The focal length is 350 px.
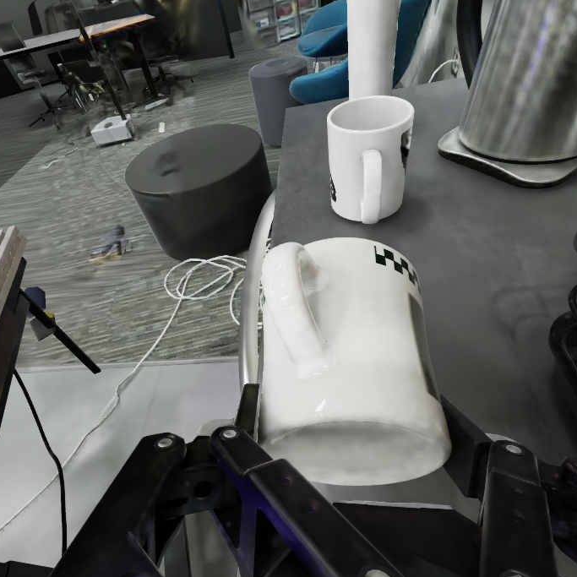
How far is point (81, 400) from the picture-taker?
4.345ft

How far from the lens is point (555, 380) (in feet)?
0.85

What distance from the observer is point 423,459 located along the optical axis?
0.14 meters

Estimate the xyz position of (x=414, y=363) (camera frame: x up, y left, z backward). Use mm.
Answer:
(-28, -46, -130)

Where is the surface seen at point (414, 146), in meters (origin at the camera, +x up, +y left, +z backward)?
(0.207, -0.183, -0.523)

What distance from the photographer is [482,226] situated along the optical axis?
15.03 inches

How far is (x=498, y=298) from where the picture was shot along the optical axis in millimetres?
315

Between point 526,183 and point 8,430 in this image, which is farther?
point 8,430

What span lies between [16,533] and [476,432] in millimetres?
1462

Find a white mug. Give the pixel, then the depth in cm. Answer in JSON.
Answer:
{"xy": [337, 361], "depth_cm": 12.4}

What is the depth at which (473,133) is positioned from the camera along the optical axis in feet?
1.44

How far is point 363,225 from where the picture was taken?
16.36 inches

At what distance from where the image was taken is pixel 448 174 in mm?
460

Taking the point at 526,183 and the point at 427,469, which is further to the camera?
the point at 526,183

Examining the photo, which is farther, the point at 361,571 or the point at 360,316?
the point at 360,316

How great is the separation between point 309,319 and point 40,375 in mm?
1739

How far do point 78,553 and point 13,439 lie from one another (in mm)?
1631

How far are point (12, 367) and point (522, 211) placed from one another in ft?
1.89
